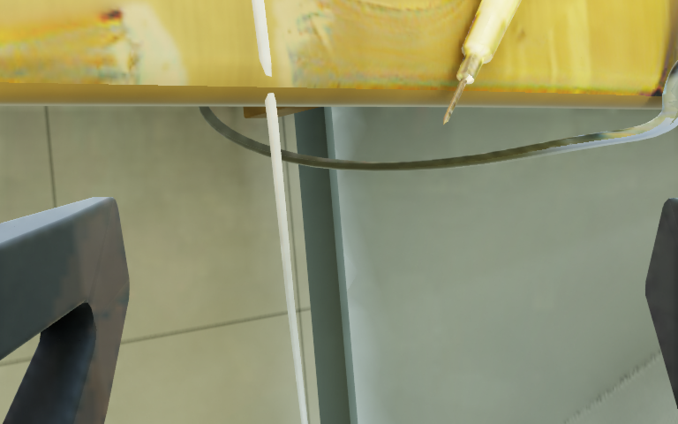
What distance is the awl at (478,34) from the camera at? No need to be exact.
21 centimeters.
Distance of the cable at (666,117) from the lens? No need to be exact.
26 centimeters.
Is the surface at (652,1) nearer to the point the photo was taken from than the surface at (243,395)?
Yes.
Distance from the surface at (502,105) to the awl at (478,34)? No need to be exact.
4 centimeters.
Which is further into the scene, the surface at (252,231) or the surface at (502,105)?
The surface at (252,231).
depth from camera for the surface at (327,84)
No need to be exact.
19 centimeters.
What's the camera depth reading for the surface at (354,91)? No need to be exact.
20 centimeters.
